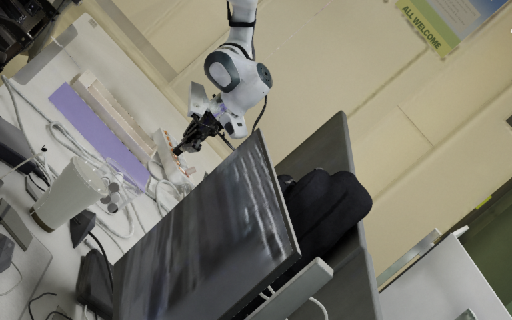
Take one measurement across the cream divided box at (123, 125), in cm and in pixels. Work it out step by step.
Physical span ≈ 28.4 cm
Endpoints: (79, 76), (152, 157)
Span in the image = √((152 - 79)² + (157 - 76)²) = 109 px
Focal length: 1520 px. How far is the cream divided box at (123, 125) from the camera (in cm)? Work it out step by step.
Depth = focal length × physical span / span in the image = 1520 × 28.4 / 109 = 396.0 cm
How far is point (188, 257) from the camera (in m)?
2.56
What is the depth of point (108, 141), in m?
3.82
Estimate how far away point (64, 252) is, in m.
2.95
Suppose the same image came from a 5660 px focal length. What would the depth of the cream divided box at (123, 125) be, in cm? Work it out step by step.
Depth = focal length × physical span / span in the image = 5660 × 28.4 / 109 = 1474.7 cm
